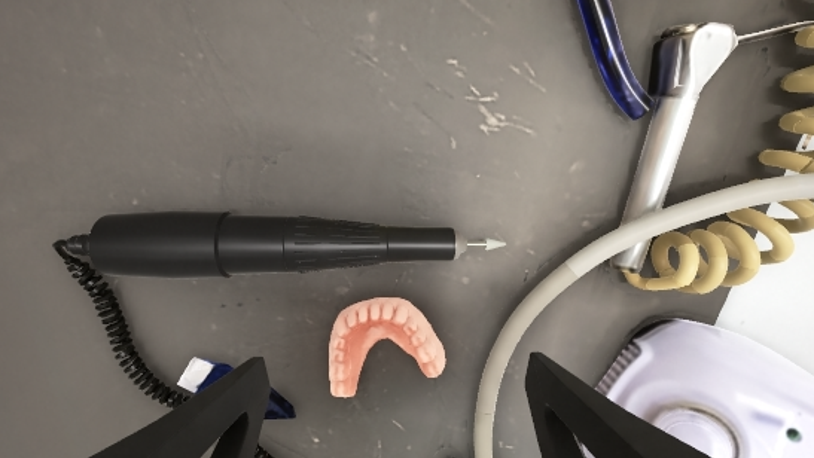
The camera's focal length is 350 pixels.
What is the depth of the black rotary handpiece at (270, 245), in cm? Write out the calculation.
True size ≈ 18.9 cm
Opposite edges: (65, 245), (502, 245)
Apparent size = 502 - 65 = 437 px
Depth = focal length × true size / apparent size = 350 × 18.9 / 437 = 15.1 cm
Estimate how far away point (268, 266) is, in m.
0.150
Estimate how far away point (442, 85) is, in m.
0.158
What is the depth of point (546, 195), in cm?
17.6
